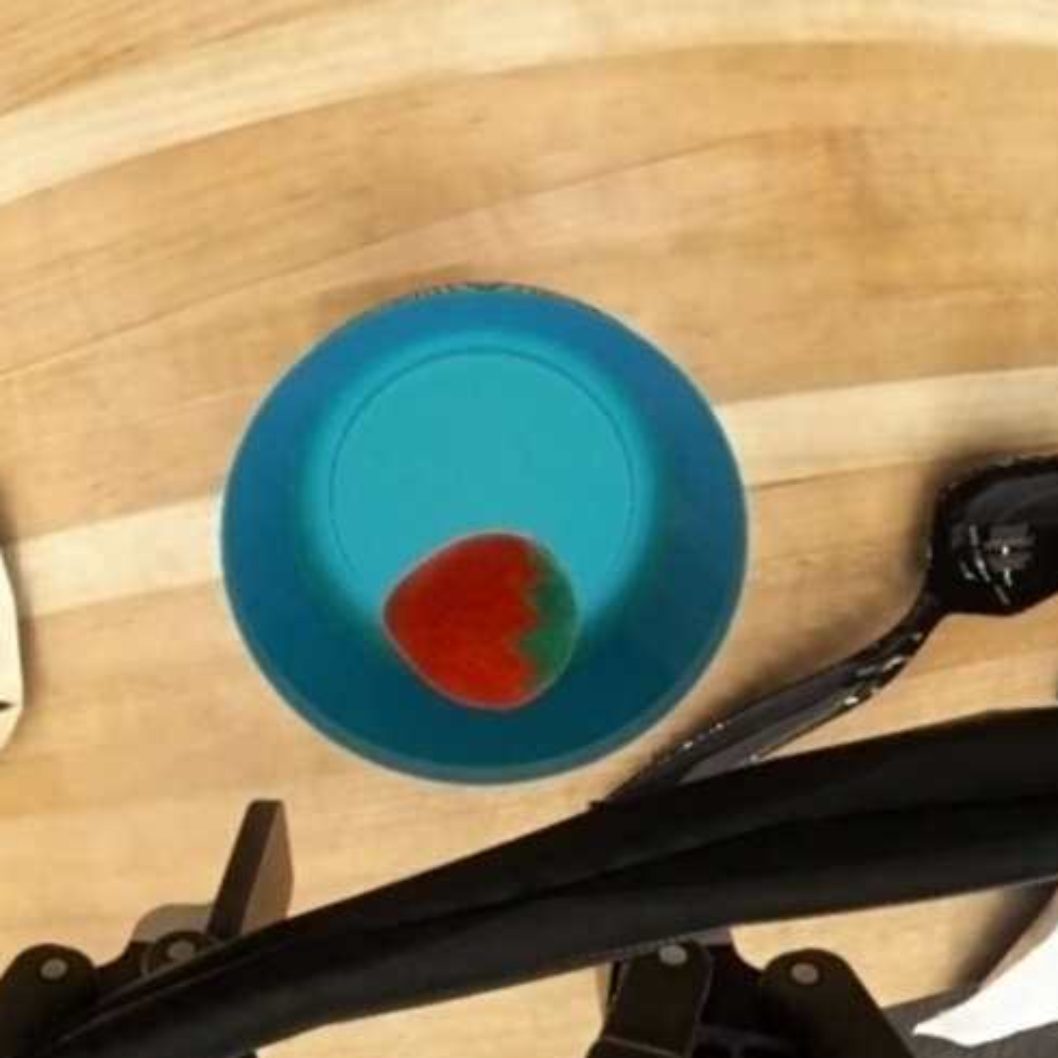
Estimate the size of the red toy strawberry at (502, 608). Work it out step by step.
Real span ≈ 4.4 cm
Edge pixels: (422, 676), (560, 561)
Span in the image = √((560 − 422)² + (676 − 561)²) = 180 px
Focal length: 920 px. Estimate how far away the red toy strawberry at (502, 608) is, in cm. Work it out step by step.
Distance = focal length × real span / span in the image = 920 × 4.4 / 180 = 22.5 cm
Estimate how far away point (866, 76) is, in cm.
21.3
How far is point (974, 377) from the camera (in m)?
0.251
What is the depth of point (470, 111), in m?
0.221
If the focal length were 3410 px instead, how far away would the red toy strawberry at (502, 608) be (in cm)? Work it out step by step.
Distance = focal length × real span / span in the image = 3410 × 4.4 / 180 = 83.4 cm
